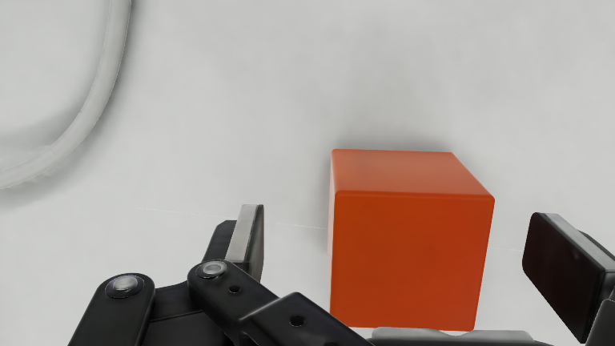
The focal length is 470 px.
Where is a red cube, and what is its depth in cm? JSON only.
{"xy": [405, 221], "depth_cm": 14.7}
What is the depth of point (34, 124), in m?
0.192
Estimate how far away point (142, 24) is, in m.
0.178
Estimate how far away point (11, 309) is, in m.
0.222
